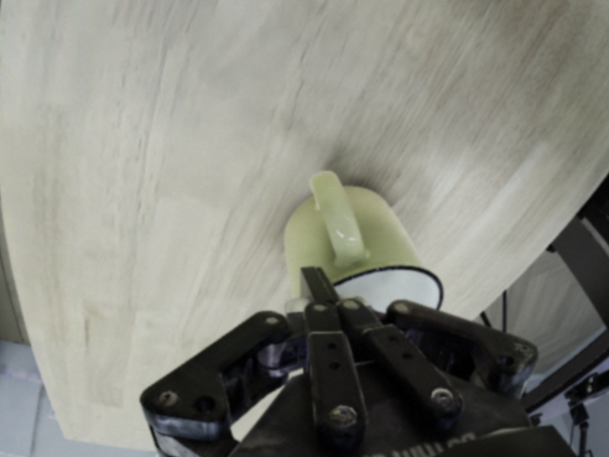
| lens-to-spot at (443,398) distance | 8 centimetres |
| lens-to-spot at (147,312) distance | 30 centimetres |
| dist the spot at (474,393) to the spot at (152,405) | 9 centimetres |
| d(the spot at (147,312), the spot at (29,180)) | 16 centimetres |
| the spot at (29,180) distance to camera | 19 centimetres |
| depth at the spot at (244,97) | 19 centimetres |
